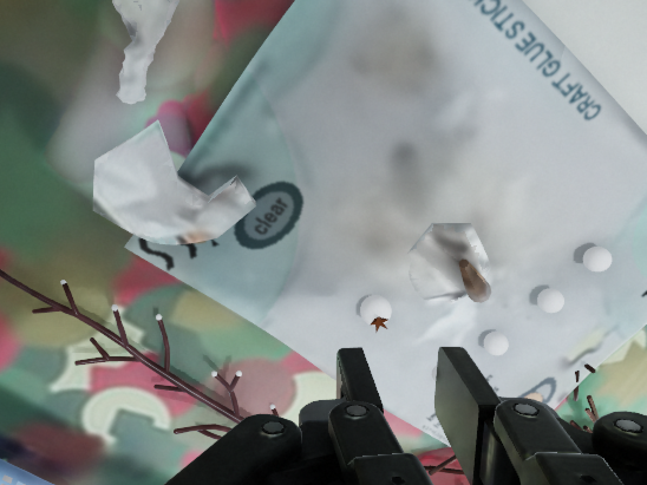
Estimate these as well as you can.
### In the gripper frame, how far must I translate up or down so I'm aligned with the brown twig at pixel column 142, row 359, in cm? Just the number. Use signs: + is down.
+2.4

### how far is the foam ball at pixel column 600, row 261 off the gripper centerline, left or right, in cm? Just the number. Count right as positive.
+8.9

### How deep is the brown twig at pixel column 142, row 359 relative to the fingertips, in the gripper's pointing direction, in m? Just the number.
0.065

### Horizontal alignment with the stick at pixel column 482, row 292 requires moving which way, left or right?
right

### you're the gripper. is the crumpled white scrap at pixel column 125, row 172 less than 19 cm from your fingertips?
yes

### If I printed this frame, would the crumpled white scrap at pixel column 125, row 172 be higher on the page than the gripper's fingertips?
yes

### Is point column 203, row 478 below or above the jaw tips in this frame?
below

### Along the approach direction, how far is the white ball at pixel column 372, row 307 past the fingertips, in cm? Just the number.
6.1

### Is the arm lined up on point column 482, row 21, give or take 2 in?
no

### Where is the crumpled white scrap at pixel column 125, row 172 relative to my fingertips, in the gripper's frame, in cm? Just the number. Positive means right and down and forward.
(-8.8, -5.5, +4.7)

